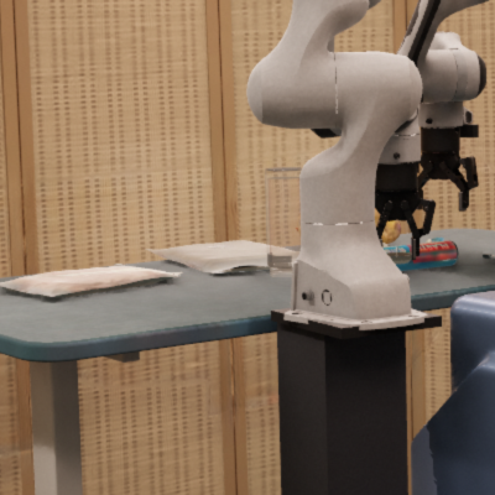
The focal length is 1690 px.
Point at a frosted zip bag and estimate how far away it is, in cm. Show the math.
Position in the image: (109, 279)
Opposite edges: (9, 290), (165, 271)
Span in the image = sqrt((165 - 9)^2 + (290 - 271)^2) = 157 px
Physical span ≈ 28.3 cm
Distance = focal length * physical span / span in the image = 1690 * 28.3 / 157 = 304.6 cm
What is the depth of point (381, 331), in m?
2.399
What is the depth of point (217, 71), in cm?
368.0
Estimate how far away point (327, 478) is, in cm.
246.4
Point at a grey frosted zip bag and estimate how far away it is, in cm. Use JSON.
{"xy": [239, 255], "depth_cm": 314.9}
